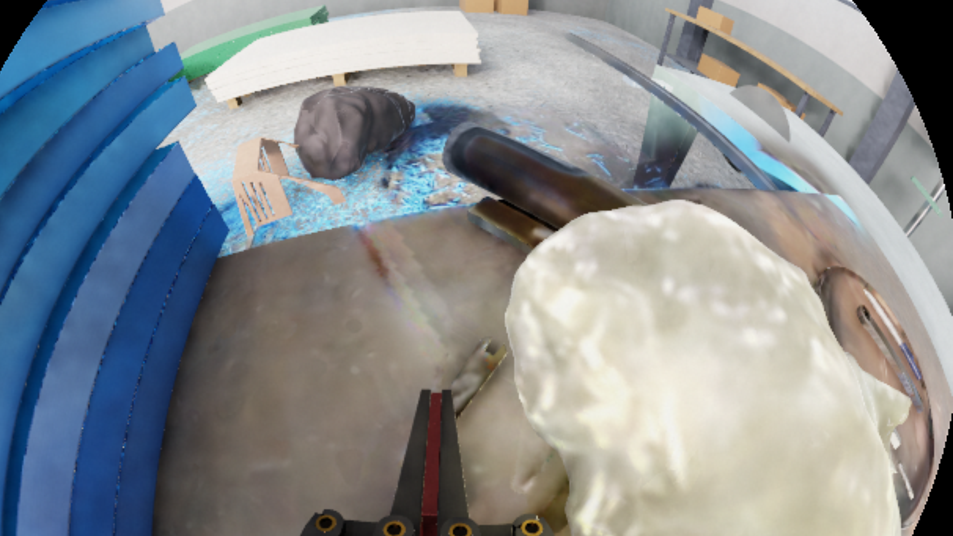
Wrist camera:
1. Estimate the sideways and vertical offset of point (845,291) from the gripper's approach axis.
44.0 centimetres right, then 4.9 centimetres up
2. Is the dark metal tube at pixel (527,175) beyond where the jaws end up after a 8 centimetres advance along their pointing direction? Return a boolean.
true
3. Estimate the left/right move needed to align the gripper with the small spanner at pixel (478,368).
2.1 centimetres right
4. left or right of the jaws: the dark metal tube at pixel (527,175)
right
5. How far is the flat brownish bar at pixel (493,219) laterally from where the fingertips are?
3.6 centimetres right
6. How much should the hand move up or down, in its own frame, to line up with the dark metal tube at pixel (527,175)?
10.8 centimetres up
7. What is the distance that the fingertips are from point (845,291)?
44.9 centimetres
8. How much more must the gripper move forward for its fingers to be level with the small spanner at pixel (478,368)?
2.8 centimetres
